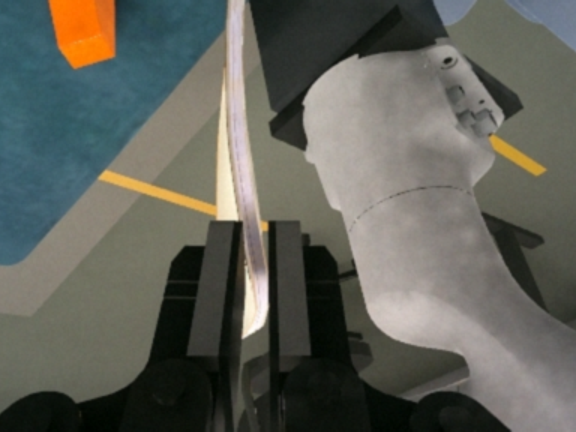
Q: distance between pixel (x=320, y=426) and pixel (x=293, y=411), in metres? Return JSON.
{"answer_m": 0.004}
Depth estimate for pixel (x=558, y=357), please. I need it in metres. Return JSON.
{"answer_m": 0.365}
Say the depth of pixel (x=380, y=240). I need it in metres. Return JSON.
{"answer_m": 0.451}
